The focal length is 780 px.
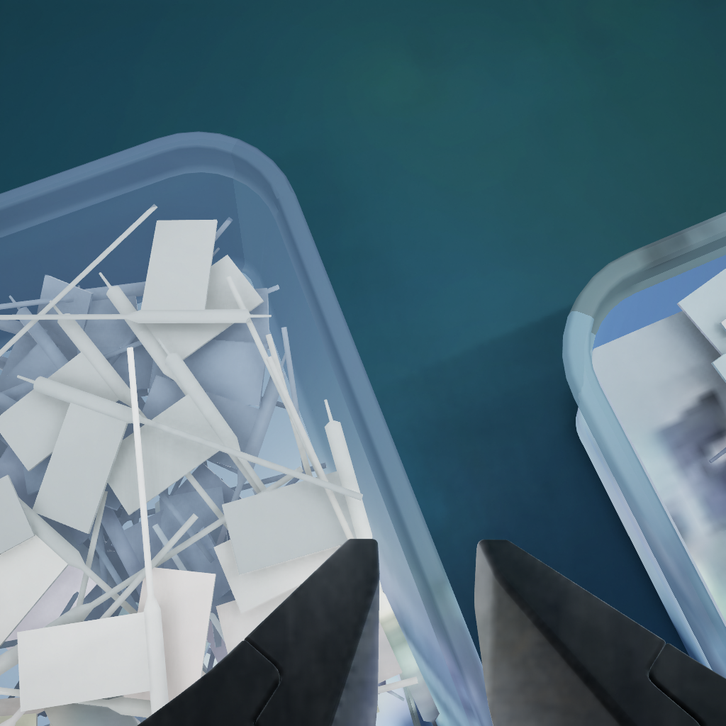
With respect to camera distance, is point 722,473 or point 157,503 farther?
point 157,503

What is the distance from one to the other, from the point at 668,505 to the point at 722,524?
10 mm

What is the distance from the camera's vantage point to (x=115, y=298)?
184 mm

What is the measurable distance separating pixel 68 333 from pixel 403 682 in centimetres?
10.7

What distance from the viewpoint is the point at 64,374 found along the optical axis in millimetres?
180

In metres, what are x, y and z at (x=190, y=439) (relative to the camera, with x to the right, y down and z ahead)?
(-0.037, 0.016, 0.167)

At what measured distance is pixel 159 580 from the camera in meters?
0.160

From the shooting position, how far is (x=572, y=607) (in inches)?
3.21

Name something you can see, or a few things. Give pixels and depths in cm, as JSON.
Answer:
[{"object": "white tabbed rod", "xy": [164, 285], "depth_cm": 18.1}]

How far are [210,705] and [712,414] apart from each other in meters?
0.124

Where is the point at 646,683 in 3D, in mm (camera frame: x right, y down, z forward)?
(24, 27, 65)

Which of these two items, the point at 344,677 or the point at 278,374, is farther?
the point at 278,374

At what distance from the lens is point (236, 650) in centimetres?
7.1

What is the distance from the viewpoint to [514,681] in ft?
0.280

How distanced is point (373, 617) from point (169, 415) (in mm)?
100

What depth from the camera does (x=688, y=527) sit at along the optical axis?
0.148 metres

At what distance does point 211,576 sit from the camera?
0.160 m

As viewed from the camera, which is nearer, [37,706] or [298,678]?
[298,678]
